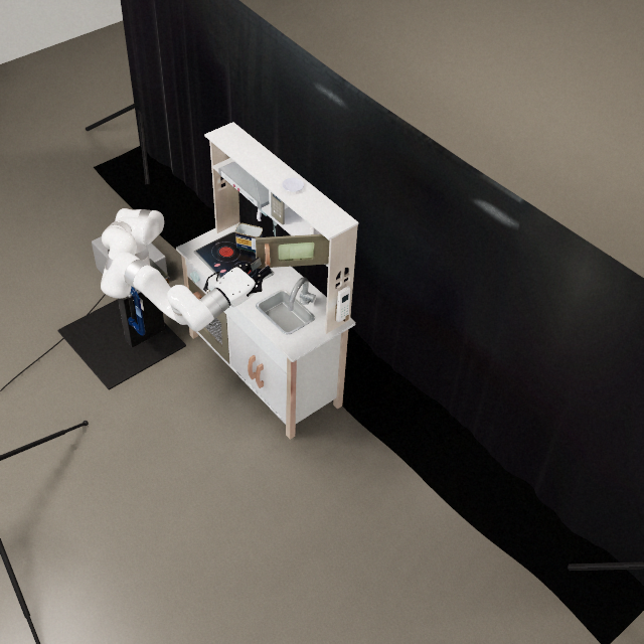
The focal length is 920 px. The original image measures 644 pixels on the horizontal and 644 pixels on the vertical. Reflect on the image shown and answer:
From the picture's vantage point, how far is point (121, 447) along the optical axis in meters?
3.46

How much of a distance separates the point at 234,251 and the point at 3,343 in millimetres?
1083

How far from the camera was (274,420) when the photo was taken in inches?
140.52

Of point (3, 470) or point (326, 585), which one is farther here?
point (3, 470)

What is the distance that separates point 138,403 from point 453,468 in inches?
48.74

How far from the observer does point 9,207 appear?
435.8cm

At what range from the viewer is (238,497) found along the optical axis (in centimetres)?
333.0

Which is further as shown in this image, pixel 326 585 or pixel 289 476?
pixel 289 476

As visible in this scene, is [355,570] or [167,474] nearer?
[355,570]

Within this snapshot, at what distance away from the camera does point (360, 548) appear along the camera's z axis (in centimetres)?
320.7

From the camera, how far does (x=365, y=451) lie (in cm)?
348.5

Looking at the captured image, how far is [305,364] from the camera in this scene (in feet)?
10.72

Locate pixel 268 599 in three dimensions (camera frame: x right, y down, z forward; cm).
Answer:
(-17.9, 92.1, 307.0)

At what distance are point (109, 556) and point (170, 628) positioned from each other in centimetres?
34.5

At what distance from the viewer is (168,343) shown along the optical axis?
3800 mm

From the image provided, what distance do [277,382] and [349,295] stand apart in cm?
47.3

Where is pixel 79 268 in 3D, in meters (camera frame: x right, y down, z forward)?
(-1.074, -0.239, 4.099)
